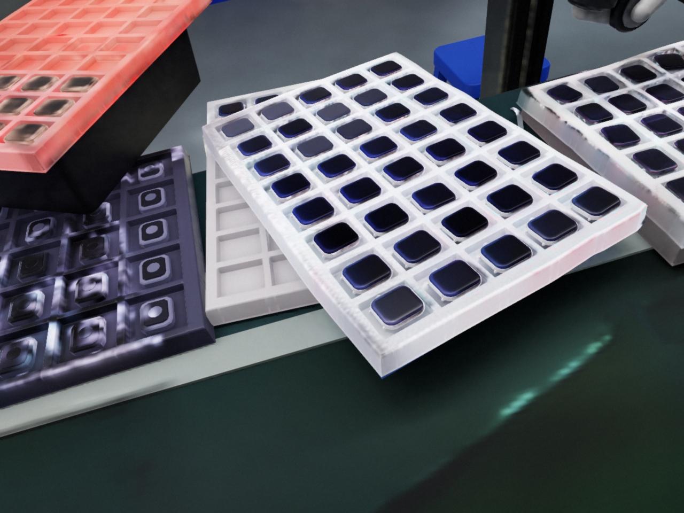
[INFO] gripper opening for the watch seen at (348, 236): 4 cm
